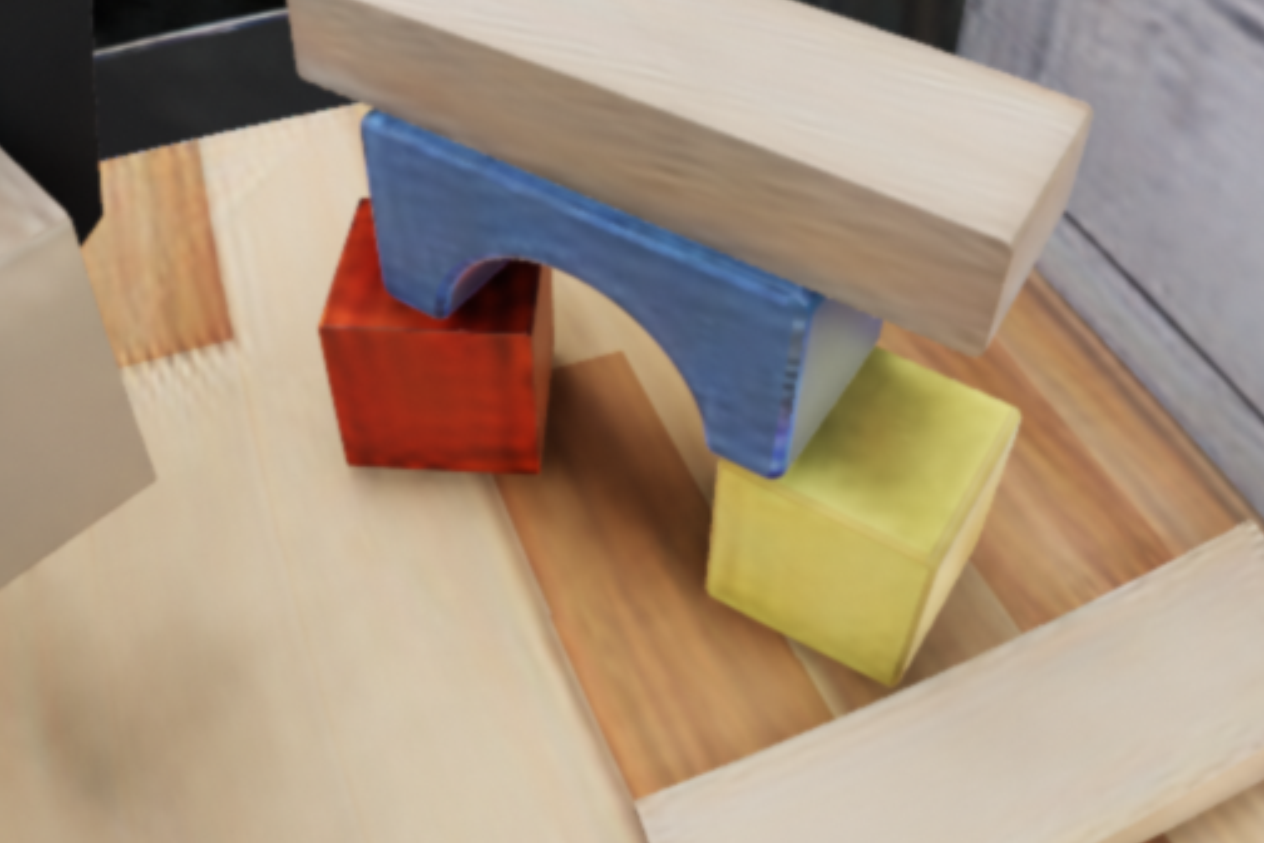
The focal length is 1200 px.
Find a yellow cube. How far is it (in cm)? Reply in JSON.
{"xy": [909, 515], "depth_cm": 13.8}
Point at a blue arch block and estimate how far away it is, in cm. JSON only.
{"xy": [736, 314], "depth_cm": 12.5}
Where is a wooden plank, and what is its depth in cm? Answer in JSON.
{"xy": [1212, 721], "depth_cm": 13.3}
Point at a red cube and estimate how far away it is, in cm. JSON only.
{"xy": [427, 367], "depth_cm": 15.7}
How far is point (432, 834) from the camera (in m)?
0.13
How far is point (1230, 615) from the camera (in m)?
0.14
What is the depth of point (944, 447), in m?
0.15
